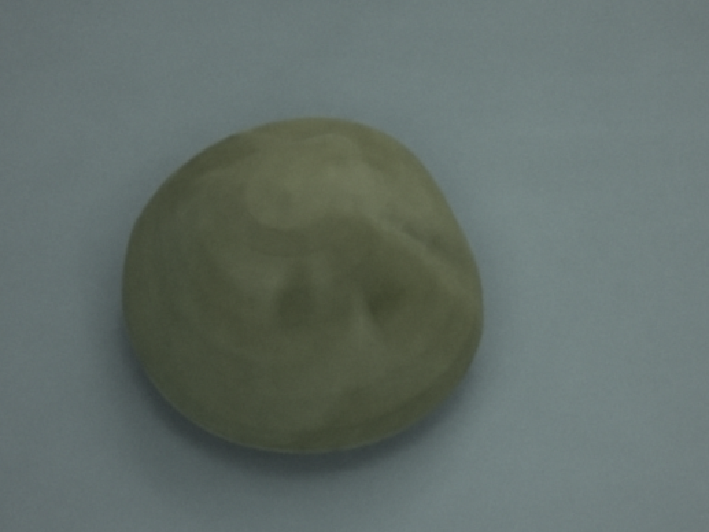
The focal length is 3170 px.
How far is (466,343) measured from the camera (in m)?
0.54

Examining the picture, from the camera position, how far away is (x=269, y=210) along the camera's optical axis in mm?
517

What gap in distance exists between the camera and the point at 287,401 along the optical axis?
1.726 feet

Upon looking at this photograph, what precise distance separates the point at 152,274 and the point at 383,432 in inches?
1.86

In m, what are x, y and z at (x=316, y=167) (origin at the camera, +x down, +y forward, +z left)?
(-0.016, 0.522, 0.006)

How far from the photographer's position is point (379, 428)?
0.54 meters

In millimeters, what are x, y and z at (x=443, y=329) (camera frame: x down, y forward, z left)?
(11, 533, -15)

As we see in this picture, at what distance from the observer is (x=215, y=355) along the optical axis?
20.69 inches

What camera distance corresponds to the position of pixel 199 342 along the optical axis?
526 mm

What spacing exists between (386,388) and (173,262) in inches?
1.63

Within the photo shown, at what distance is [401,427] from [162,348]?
43mm

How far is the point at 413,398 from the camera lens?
1.750ft

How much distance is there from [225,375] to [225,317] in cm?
1.1

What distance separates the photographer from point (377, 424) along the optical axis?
53.3cm

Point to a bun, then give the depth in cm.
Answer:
(261, 229), 51.7 cm
